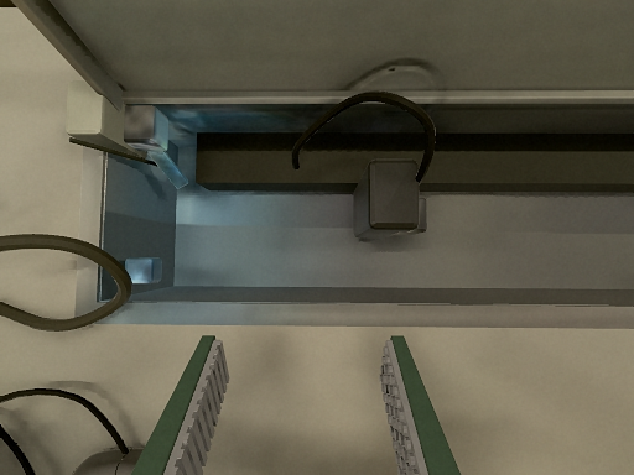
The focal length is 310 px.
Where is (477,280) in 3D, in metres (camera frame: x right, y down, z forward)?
(0.135, 0.036, 0.266)

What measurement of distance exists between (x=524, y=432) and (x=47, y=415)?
0.865 feet

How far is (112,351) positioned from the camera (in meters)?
0.18

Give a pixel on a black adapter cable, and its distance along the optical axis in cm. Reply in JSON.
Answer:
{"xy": [365, 95], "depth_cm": 15.3}

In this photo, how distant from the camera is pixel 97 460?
0.16 meters

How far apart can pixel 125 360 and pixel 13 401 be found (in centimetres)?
6.7

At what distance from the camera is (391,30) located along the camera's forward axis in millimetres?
141

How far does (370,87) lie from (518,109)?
104mm

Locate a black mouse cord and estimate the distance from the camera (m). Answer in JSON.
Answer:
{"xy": [29, 392], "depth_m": 0.156}

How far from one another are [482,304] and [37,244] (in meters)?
0.21

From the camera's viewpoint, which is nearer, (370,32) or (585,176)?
(370,32)

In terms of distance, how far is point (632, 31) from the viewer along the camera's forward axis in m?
0.14

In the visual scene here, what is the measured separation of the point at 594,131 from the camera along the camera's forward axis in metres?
0.24

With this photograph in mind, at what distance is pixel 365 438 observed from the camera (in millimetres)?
173

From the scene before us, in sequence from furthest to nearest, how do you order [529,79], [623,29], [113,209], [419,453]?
1. [113,209]
2. [529,79]
3. [623,29]
4. [419,453]

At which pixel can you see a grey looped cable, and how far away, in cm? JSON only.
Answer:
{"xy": [77, 323], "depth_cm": 17.1}

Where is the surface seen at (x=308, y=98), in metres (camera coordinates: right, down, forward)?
(-0.004, -0.078, 0.175)

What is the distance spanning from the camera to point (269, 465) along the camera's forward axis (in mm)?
173

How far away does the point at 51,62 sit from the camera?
0.616 feet

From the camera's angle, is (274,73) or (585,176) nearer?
(274,73)
